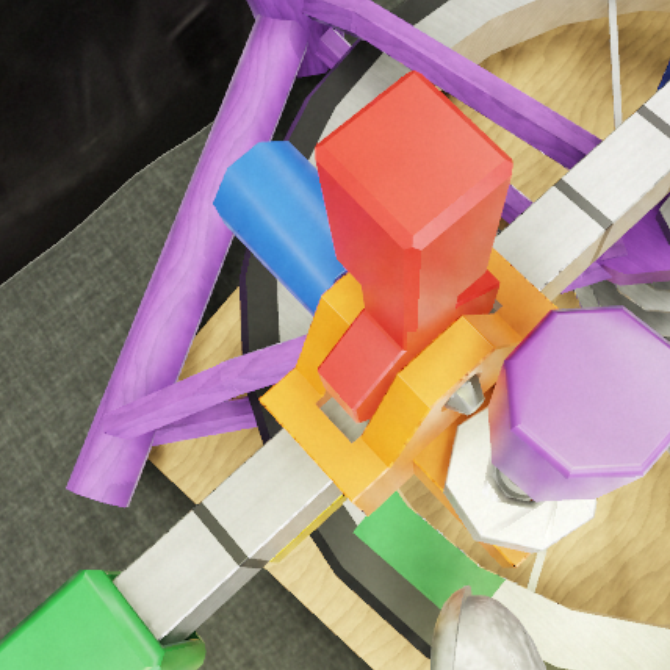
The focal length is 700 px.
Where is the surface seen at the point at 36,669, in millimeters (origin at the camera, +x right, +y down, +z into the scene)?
(-43, 49, 101)

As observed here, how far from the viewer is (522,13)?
0.257m

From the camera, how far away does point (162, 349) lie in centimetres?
24.4

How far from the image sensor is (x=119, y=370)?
24.5cm

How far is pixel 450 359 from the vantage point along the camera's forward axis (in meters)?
0.092

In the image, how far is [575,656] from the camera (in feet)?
0.608

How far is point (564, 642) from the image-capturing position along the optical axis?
0.614 feet

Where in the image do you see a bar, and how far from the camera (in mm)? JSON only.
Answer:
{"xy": [623, 176], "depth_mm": 118}

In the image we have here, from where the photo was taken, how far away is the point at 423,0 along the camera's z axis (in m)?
0.265

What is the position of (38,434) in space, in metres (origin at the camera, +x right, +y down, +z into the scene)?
(-0.126, 0.043, 0.306)

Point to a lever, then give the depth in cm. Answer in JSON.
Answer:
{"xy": [409, 165], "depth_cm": 5.8}

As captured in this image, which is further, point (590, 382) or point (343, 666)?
point (343, 666)

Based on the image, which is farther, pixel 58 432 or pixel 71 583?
pixel 58 432

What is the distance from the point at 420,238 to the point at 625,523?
0.215m

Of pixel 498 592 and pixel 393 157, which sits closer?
pixel 393 157

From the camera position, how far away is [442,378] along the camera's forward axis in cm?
9.2

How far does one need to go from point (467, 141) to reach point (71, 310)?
28.8cm

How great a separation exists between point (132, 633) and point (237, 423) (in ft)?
0.502

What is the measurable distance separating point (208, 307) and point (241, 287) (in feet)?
0.207
